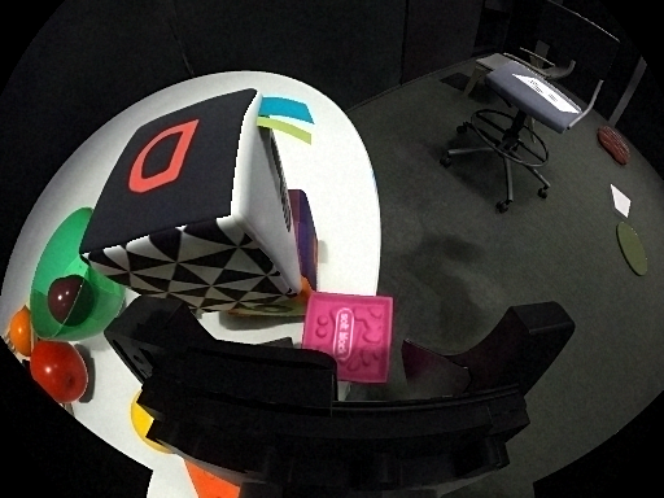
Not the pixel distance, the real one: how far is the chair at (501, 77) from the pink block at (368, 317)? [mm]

~1286 mm.

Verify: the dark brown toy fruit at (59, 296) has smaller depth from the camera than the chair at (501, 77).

Yes.

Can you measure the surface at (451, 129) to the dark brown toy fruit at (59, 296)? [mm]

~1892 mm.

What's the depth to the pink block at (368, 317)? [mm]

~150 mm.

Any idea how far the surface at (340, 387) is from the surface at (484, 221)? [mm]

~1205 mm.

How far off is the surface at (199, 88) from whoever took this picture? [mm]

~464 mm.

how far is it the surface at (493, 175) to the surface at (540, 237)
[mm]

~456 mm.

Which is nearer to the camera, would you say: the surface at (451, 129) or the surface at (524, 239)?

The surface at (524, 239).

